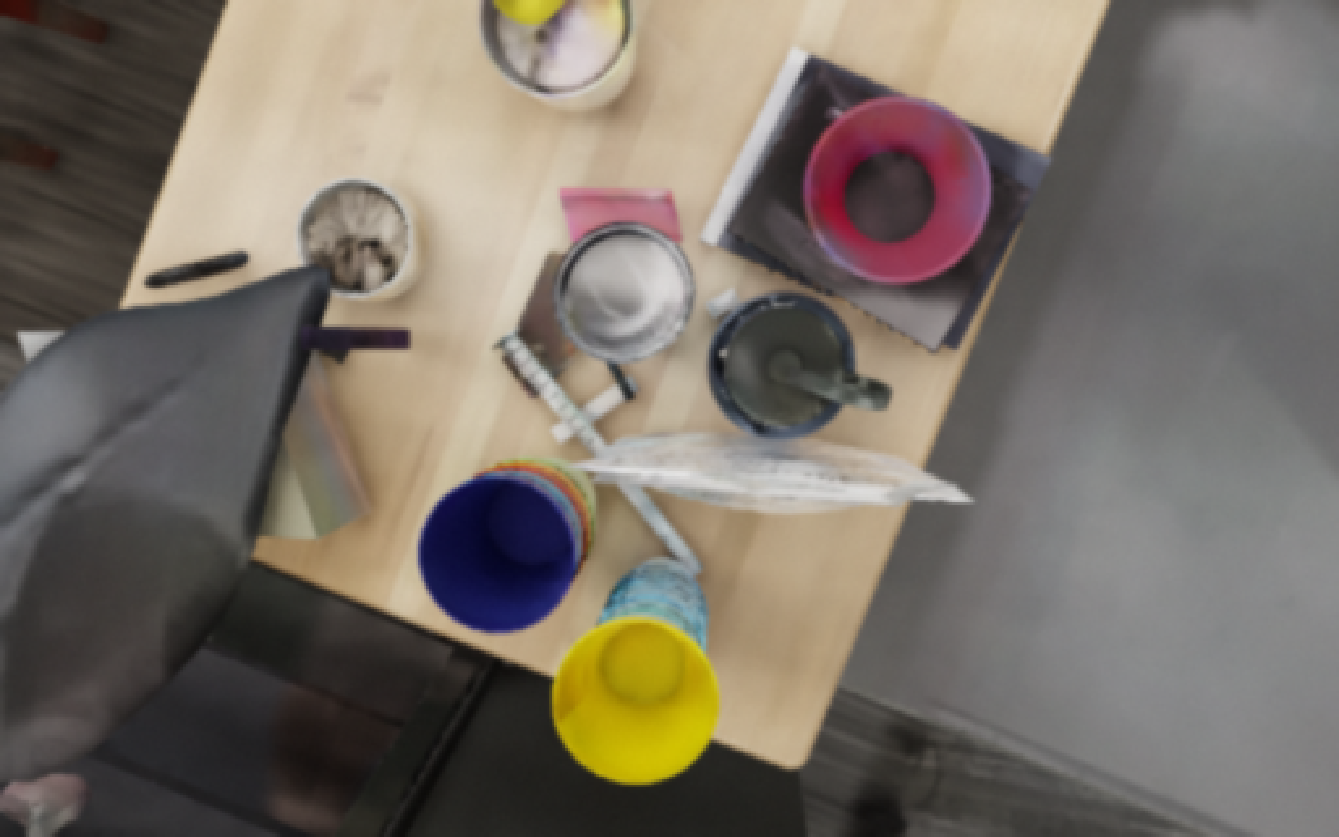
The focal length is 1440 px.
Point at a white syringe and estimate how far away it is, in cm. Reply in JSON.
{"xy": [566, 411], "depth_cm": 103.6}
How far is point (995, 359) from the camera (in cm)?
205.8
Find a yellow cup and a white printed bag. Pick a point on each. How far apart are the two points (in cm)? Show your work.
Yellow cup: at (636, 712), depth ≈ 82.3 cm
White printed bag: at (749, 472), depth ≈ 81.3 cm
Offset in the image plane ≈ 15.2 cm
Depth offset = 82.3 − 81.3 = 1.0 cm
Straight-line distance = √(offset in the image plane² + depth offset²) = √(15.2² + 1.0²) = 15.2 cm
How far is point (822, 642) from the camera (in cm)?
106.1
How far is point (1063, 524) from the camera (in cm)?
207.3
